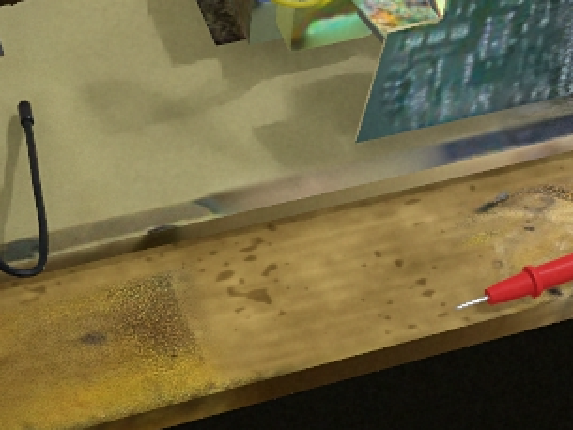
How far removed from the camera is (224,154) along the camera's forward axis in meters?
1.173

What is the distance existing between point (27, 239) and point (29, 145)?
40 mm

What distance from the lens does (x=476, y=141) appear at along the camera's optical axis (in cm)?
118.7

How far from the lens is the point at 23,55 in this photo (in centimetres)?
120.1

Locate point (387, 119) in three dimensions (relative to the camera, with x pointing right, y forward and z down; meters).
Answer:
(0.044, 1.175, -0.041)

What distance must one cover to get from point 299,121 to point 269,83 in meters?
0.025

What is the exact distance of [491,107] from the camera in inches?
47.00

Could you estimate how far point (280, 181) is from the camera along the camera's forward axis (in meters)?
1.166

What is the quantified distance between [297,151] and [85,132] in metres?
0.091

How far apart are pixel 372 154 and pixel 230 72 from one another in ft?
0.249

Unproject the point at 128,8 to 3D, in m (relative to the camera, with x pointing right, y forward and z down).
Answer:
(-0.070, 1.222, -0.092)

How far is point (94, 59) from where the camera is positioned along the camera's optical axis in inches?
47.34

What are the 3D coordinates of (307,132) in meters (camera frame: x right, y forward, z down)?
(0.009, 1.184, -0.036)

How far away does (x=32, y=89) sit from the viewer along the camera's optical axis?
46.83 inches

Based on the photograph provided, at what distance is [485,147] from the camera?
118.5 cm

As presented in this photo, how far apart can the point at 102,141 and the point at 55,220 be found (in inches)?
1.86

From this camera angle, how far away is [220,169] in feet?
3.833
